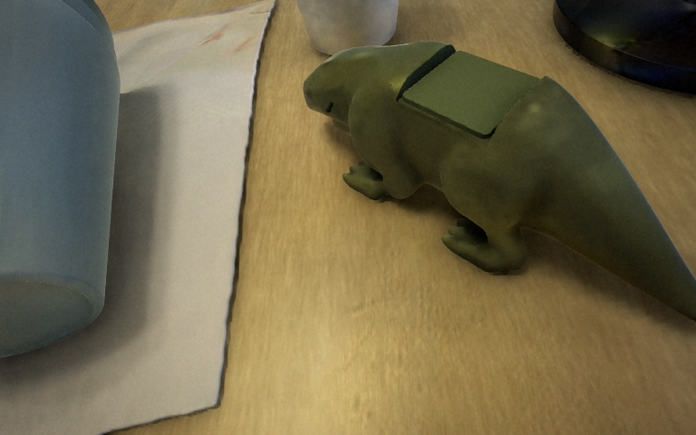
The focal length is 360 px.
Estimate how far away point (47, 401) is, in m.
0.120
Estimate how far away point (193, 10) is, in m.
0.288
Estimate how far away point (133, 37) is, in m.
0.265
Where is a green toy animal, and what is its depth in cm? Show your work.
Pixel: (386, 102)
Endpoints: (307, 105), (659, 220)
Size in pixels = sqrt((659 - 307)**2 + (220 - 105)**2) = 370 px
Physical size ~ 12.7 cm
Depth = focal length * physical size / size in pixels = 360 * 12.7 / 370 = 12.4 cm
